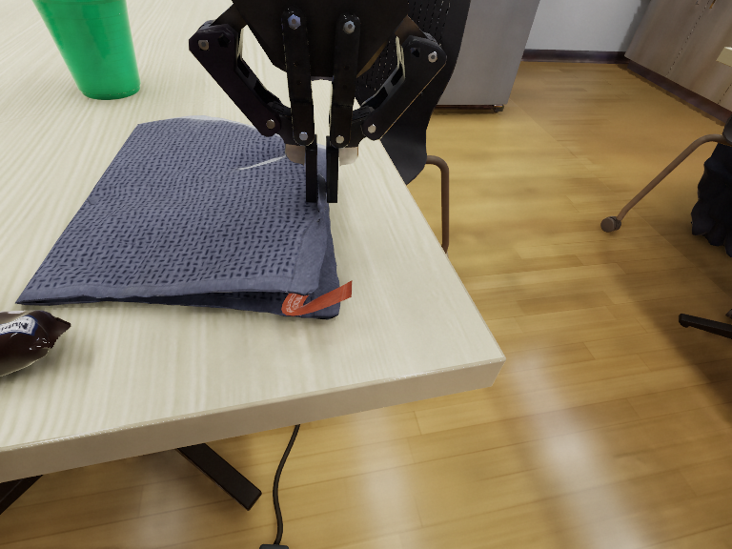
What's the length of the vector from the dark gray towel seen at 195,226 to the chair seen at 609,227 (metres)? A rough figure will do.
About 1.62 m.
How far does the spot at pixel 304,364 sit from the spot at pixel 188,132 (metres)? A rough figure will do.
That's roughly 0.26 m.
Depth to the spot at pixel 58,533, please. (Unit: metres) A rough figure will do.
I'd estimate 0.73 m.
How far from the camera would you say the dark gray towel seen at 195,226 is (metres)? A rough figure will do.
Looks like 0.26 m.
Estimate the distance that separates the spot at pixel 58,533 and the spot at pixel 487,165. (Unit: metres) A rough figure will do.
That's roughly 1.82 m.
